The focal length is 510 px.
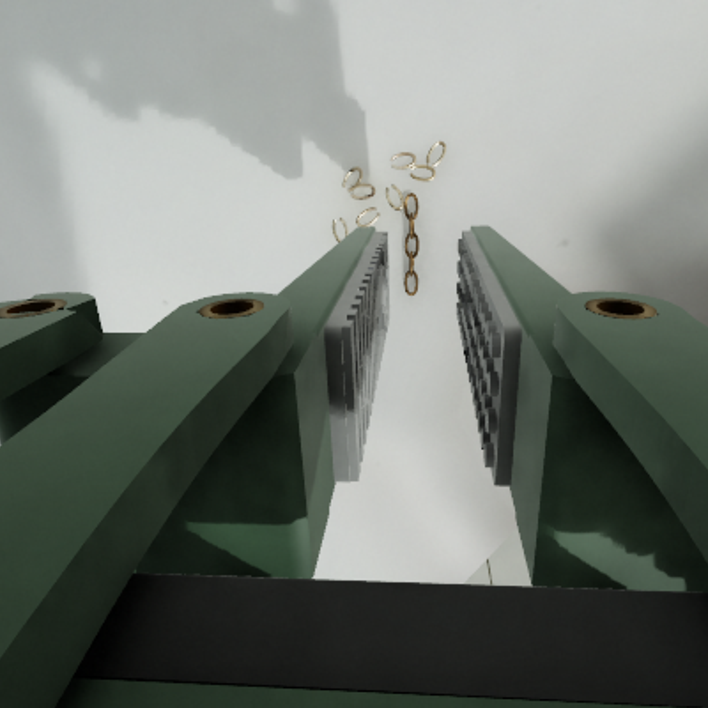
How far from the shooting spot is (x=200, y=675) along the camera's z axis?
0.071ft

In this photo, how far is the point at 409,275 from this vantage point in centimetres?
19.7

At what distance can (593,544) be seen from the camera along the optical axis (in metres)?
0.048

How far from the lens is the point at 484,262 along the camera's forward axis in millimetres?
85

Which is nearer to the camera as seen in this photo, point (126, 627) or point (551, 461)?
point (126, 627)

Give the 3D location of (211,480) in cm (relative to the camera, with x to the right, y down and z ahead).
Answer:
(-1.3, 1.2, 5.0)

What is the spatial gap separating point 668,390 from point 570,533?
2.3 centimetres

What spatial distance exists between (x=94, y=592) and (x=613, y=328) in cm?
3.8

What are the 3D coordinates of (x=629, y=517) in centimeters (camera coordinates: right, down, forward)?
(2.6, 1.5, 4.6)

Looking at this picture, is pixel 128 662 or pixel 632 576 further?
pixel 632 576

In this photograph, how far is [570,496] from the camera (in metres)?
0.046

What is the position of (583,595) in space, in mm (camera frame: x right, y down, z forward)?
(10, 11, 23)

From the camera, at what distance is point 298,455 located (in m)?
0.049

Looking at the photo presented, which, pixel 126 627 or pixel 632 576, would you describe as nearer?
pixel 126 627

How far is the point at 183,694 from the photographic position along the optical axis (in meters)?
0.020

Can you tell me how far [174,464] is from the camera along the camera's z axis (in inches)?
1.14

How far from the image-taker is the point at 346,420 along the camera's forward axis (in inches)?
2.49

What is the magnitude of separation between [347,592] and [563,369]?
0.094 feet

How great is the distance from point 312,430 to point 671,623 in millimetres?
37

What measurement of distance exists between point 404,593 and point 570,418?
0.026 meters
